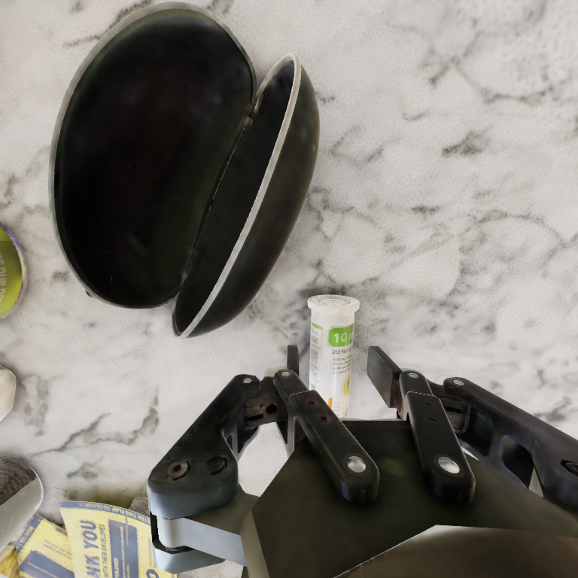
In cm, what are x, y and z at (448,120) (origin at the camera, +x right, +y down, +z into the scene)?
(10.6, -11.2, 15.6)

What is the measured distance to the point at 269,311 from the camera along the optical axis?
0.577 feet

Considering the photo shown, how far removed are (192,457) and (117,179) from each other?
152mm

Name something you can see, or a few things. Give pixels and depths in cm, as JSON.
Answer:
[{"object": "black oval case", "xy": [140, 223], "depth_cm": 15.6}]

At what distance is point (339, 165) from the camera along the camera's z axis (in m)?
0.160

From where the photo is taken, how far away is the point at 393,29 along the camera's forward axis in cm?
14.8

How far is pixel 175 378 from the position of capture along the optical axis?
18.4 cm

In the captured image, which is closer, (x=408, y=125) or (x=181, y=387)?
(x=408, y=125)

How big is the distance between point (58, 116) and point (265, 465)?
0.250 m

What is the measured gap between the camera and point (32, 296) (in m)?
0.172

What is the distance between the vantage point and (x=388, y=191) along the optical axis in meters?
0.163

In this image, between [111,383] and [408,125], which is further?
[111,383]

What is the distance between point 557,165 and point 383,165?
120 millimetres

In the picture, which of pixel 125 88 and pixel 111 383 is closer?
pixel 125 88

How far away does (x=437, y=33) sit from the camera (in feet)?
0.486

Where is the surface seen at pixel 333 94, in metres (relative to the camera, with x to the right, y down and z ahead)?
(0.029, -0.127, 0.153)

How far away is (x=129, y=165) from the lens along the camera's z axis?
0.460 ft

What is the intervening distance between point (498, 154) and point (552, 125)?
0.038m
